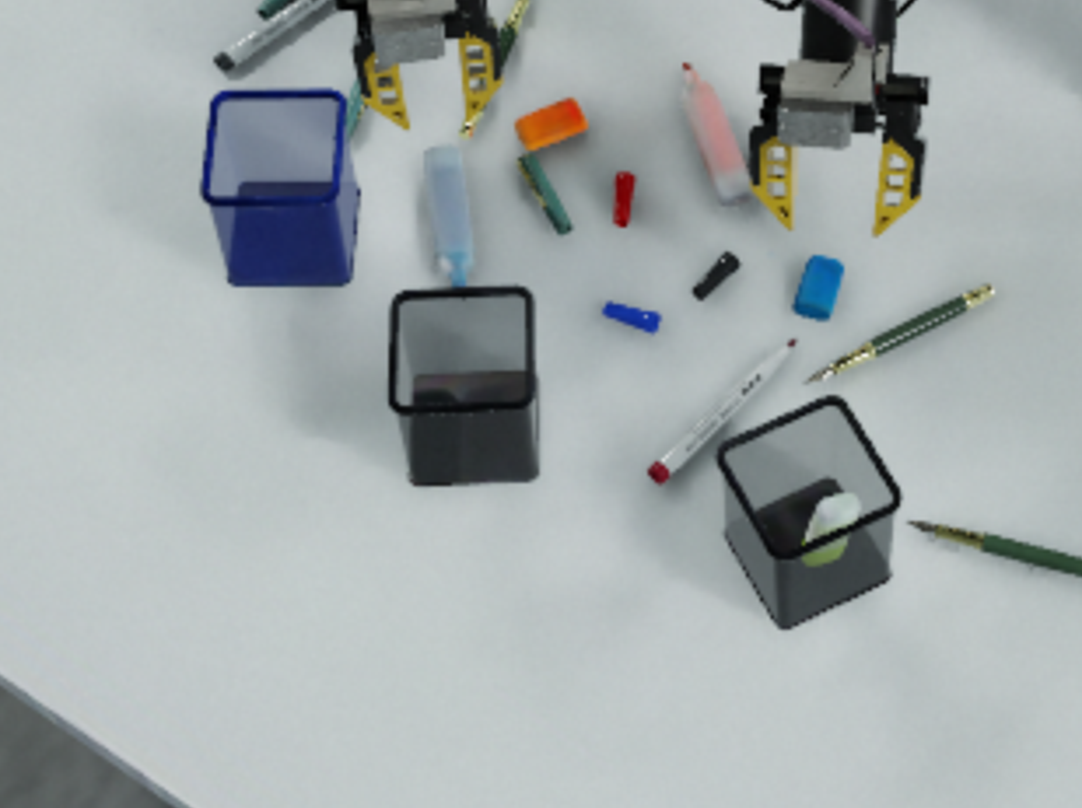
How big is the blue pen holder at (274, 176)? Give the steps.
Actual size ~ 12.8 cm
Opposite edges: (280, 87), (280, 286)
Size in the image = 286 - 87 = 199 px
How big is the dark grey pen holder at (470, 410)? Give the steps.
Actual size ~ 12.5 cm
Opposite edges: (459, 287), (467, 485)
Size in the image = sqrt((467 - 459)**2 + (485 - 287)**2) = 198 px
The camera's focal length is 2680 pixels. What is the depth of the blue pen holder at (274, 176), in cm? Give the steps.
Distance from the camera = focal length * actual size / size in the image = 2680 * 12.8 / 199 = 172.4 cm
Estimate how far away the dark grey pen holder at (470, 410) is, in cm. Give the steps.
Distance from the camera = focal length * actual size / size in the image = 2680 * 12.5 / 198 = 169.2 cm
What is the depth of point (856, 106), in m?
1.53
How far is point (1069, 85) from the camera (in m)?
1.81
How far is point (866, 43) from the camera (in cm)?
151.8
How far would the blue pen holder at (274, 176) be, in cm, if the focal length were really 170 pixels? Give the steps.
Distance from the camera = focal length * actual size / size in the image = 170 * 12.8 / 199 = 10.9 cm
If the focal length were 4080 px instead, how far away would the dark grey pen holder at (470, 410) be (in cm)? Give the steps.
Distance from the camera = focal length * actual size / size in the image = 4080 * 12.5 / 198 = 257.6 cm
